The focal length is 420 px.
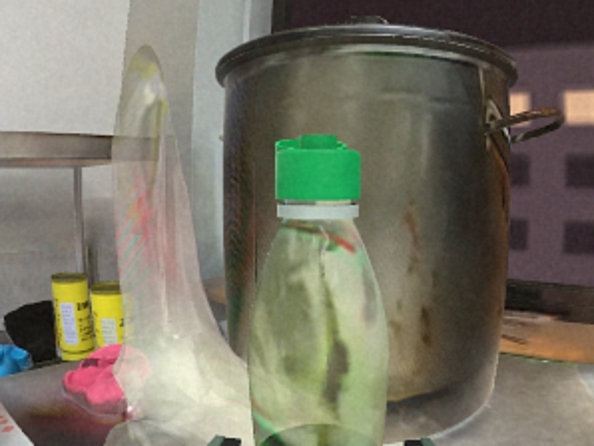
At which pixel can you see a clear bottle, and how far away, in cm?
[309,411], 14.9 cm

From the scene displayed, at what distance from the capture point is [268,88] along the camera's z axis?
1.032ft

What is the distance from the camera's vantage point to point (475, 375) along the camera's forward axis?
12.88 inches

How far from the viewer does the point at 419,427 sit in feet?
1.02

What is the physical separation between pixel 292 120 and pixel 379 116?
0.211ft

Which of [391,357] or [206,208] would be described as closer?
[391,357]

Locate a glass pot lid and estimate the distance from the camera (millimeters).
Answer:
[379, 24], 267 millimeters

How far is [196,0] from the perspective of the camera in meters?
1.00

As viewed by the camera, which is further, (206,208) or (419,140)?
(206,208)

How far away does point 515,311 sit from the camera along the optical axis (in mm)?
703

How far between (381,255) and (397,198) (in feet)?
0.14

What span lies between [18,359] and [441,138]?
2.761 feet

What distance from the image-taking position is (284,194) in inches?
6.28

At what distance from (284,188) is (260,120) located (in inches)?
7.01

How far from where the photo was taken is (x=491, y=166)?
0.31 meters

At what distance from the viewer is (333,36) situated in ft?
0.90

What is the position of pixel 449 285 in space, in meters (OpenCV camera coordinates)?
(0.113, 0.048, 0.301)

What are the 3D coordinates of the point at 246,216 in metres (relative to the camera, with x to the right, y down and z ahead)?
(-0.041, -0.006, 0.343)

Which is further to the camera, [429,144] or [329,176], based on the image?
[429,144]
